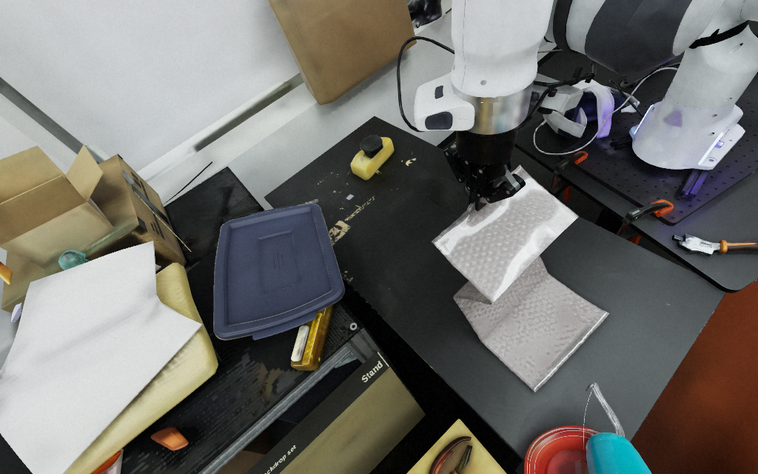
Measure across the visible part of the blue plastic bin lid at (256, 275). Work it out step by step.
Real span ≈ 26.1 cm
Edge pixels: (214, 288), (334, 253)
Span in the image = √((334 - 214)² + (288 - 253)²) = 125 px
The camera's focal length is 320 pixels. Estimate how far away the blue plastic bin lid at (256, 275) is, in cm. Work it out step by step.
Depth = focal length · real span / span in the image = 320 · 26.1 / 125 = 66.8 cm
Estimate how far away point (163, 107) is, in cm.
114.5
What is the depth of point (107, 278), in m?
0.654
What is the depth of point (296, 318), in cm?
61.3
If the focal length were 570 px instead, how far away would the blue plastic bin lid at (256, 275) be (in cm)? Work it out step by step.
Depth = focal length · real span / span in the image = 570 · 26.1 / 125 = 119.0 cm
